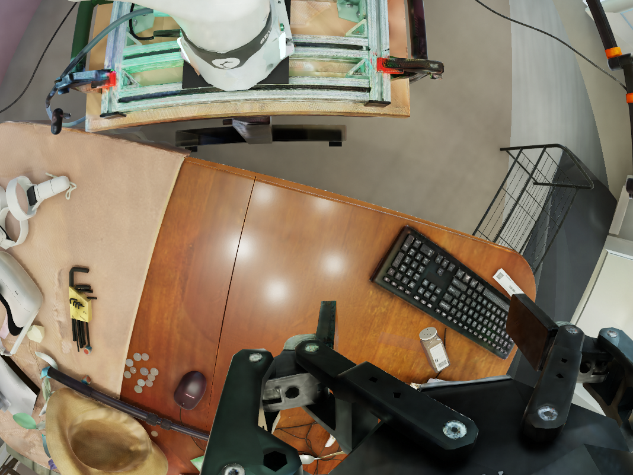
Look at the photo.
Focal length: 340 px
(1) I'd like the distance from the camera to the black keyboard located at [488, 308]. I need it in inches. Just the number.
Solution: 28.7
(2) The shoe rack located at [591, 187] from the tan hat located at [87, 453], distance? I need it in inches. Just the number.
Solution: 78.5
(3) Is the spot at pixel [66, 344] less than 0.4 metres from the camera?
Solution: no
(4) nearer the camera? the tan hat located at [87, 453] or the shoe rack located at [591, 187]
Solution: tan hat
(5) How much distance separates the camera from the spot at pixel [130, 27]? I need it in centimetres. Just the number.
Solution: 42.6
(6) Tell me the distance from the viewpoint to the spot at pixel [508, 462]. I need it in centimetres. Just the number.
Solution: 5.6
